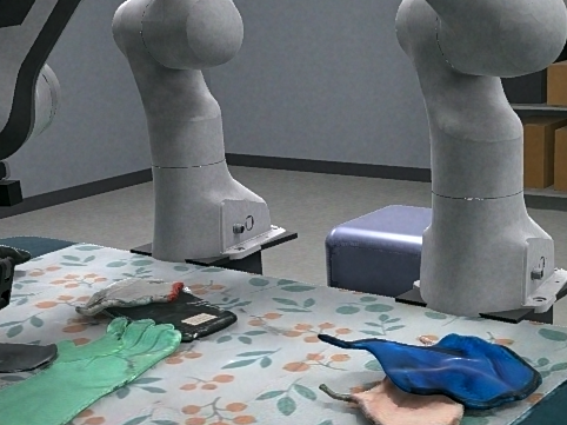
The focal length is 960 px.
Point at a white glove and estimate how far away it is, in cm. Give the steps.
Pixel: (127, 297)
Edge pixels: (88, 300), (183, 284)
Span in pixels = sqrt((183 - 88)^2 + (300 - 284)^2) = 96 px
Actual span: about 12.1 cm
Distance from the camera = focal length * actual span / span in pixels = 960 * 12.1 / 96 = 121.0 cm
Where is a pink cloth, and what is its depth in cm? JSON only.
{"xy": [424, 418], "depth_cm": 86.6}
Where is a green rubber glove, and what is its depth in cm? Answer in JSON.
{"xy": [22, 409], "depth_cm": 92.5}
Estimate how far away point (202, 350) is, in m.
1.076
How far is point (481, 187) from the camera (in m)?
1.113
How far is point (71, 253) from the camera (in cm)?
150.8
